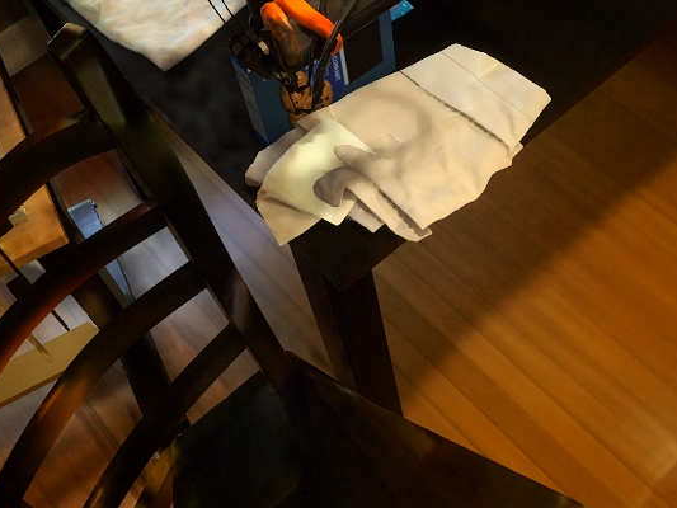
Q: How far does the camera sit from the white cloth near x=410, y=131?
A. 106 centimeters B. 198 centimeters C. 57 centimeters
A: A
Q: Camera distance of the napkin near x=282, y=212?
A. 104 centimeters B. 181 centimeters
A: A
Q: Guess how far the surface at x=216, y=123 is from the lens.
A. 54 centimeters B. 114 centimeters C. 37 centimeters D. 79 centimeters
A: B
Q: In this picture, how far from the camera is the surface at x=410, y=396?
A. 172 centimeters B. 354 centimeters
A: A
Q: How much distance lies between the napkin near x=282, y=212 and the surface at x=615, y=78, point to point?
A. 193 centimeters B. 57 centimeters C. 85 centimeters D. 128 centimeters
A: D
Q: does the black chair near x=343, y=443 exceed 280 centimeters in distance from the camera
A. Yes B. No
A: B
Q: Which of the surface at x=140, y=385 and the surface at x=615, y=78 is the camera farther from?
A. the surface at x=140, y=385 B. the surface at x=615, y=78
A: B
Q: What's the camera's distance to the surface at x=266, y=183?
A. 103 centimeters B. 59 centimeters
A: A
